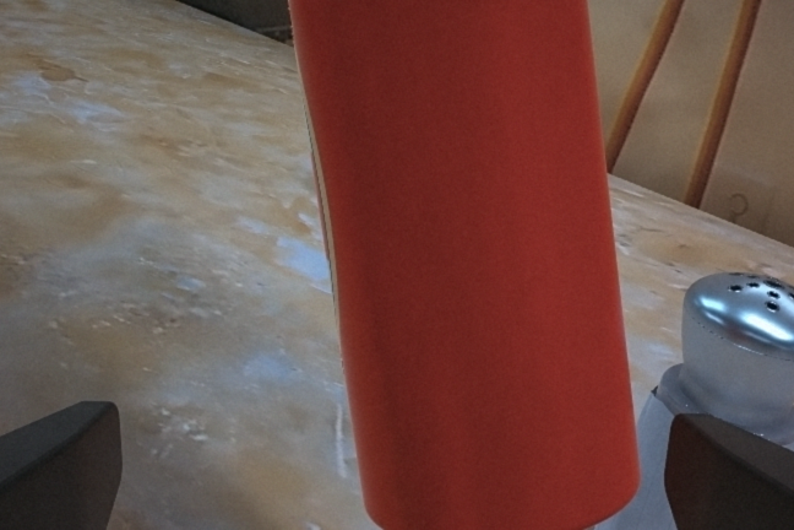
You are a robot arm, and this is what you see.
In the plane at right angles to the fingers, the tool must move to align with the surface at (505, 514) by 1.6 cm right and 1.8 cm down.
In the photo, the surface at (230, 218) is found to the left of the gripper.
In the gripper's forward direction, the gap from the tips to the surface at (505, 514) measures 1.2 cm.
For pointing at the surface at (463, 66), the required shift in the wrist image is up.
The forward offset of the surface at (230, 218) from the gripper's fingertips along the gripper's axis is 32.9 cm.
